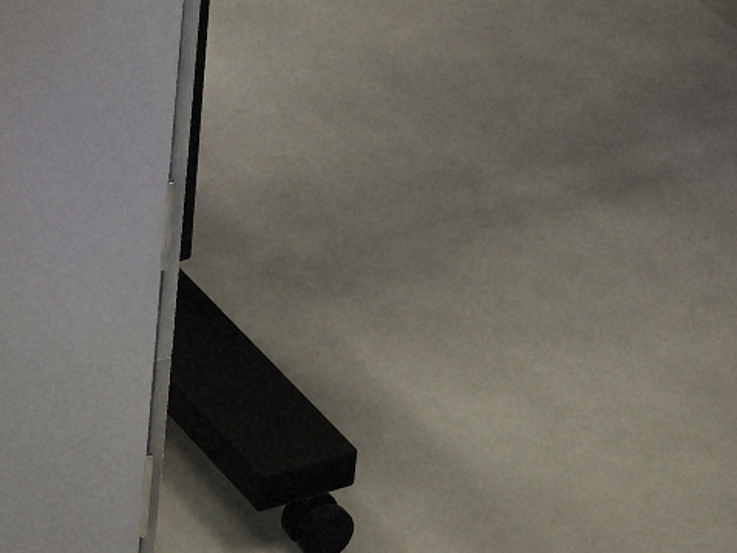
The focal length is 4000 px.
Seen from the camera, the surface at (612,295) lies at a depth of nine feet.
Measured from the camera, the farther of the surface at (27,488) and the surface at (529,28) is the surface at (529,28).
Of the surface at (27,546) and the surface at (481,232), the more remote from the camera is the surface at (481,232).
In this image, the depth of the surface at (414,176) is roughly nine feet.
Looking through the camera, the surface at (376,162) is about nine feet away.
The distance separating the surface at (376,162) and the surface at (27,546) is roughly three feet.
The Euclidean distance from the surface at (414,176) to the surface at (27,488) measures three feet.
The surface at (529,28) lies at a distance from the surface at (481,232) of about one foot.
